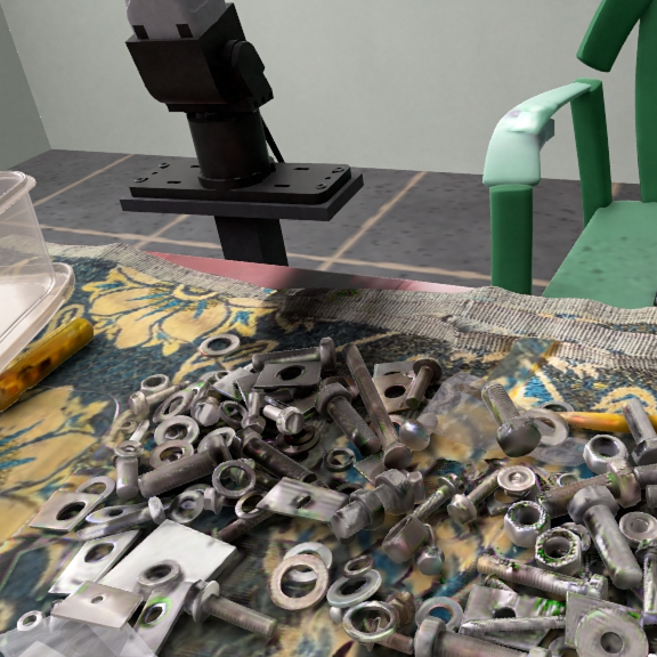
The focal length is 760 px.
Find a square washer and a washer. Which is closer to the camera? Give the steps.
Square washer: pixel (290, 489), depth ≈ 33.1 cm
Washer: pixel (355, 598), depth ≈ 28.6 cm
Depths: 28.6 < 33.1
Answer: washer
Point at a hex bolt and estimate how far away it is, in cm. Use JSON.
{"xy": [641, 422], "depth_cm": 34.5}
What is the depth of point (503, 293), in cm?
50.1
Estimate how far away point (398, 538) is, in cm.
29.9
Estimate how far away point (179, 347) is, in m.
0.471
